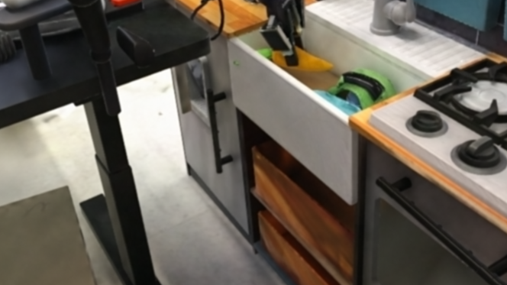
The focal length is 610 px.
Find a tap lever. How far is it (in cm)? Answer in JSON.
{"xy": [401, 18], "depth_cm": 96.8}
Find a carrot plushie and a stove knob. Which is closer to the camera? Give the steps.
Carrot plushie: pixel (316, 64), depth ≈ 104.6 cm
Stove knob: pixel (485, 147), depth ≈ 69.9 cm
Depths: 69.9 < 104.6
Answer: stove knob
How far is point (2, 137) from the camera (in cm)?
192.9
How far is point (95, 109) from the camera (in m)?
1.052
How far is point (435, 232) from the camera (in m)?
0.724
